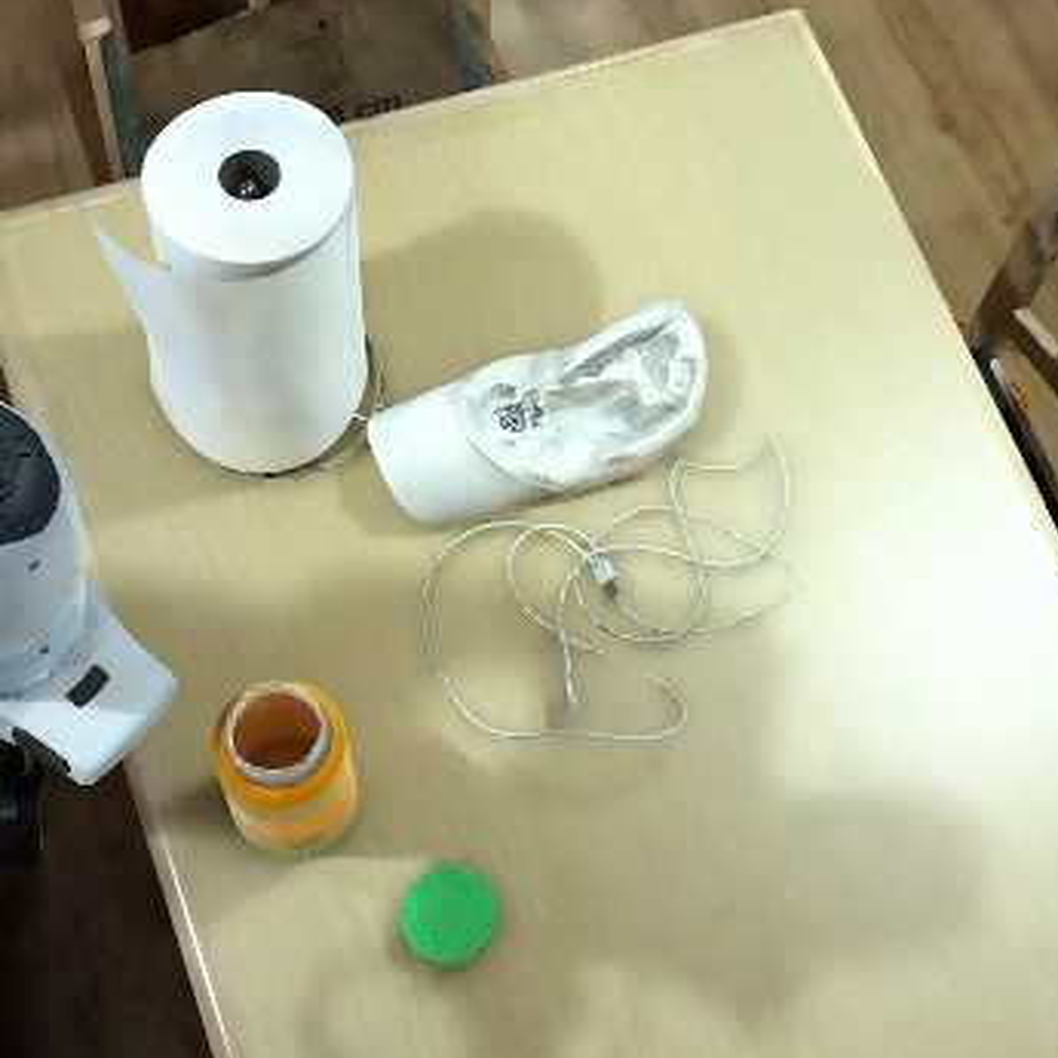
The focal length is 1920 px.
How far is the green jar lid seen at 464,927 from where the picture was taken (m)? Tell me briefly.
It's 1.39 m away.
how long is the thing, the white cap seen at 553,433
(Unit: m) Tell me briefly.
I'd put the white cap seen at 553,433 at 0.27 m.
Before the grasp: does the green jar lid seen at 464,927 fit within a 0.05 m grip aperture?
No
